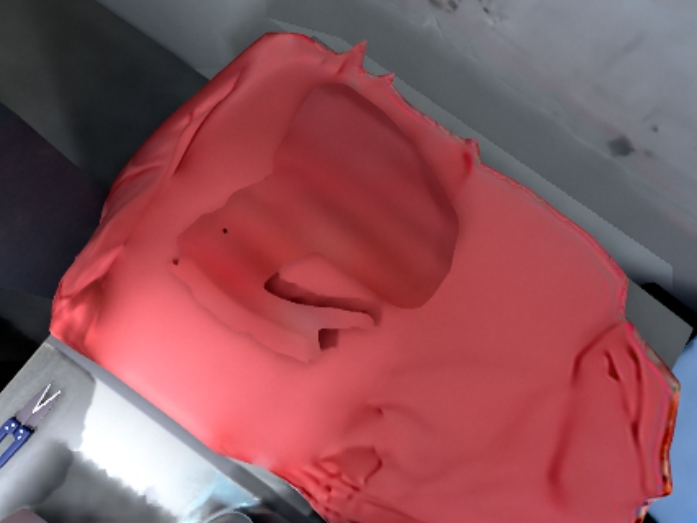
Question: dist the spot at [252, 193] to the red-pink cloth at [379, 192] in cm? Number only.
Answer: 12.1

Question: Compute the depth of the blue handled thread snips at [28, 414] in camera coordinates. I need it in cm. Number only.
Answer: 44.8

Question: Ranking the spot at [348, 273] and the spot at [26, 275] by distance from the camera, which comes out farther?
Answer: spot at [26, 275]

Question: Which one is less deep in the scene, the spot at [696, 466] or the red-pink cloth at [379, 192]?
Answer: red-pink cloth at [379, 192]

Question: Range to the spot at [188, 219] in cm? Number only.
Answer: 46.1

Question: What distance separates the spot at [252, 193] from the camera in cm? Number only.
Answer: 46.2

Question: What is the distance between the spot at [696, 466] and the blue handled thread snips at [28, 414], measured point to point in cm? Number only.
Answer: 76.4

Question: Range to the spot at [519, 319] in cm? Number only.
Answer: 46.7

